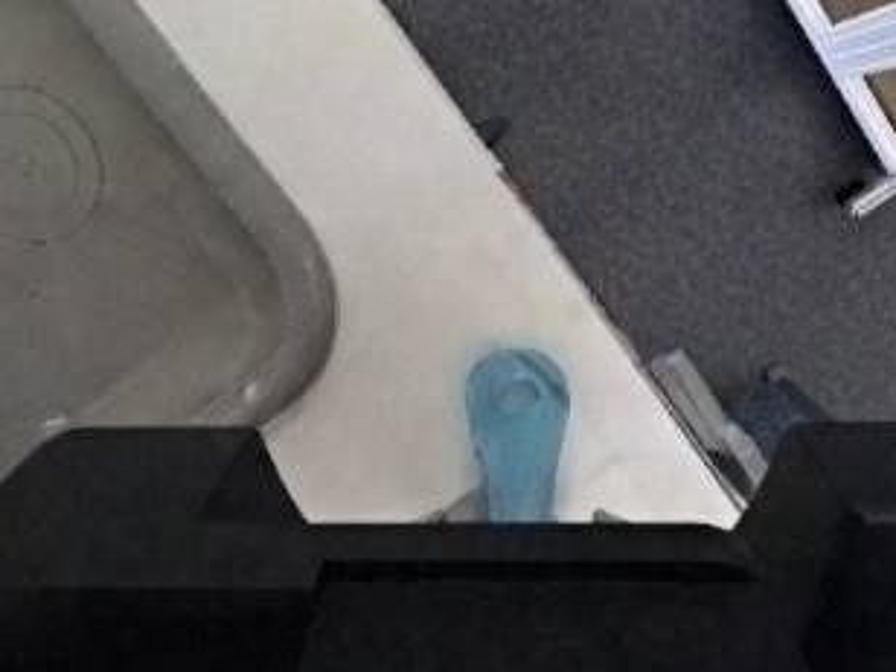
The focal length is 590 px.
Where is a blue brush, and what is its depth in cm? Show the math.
Pixel: (504, 458)
Edges: (471, 433), (563, 433)
Apparent size = 563 - 471 = 92 px
Real size ~ 2.5 cm
Depth = focal length * real size / apparent size = 590 * 2.5 / 92 = 16.0 cm
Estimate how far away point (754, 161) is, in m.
0.806
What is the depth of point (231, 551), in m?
0.039
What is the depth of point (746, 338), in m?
0.860
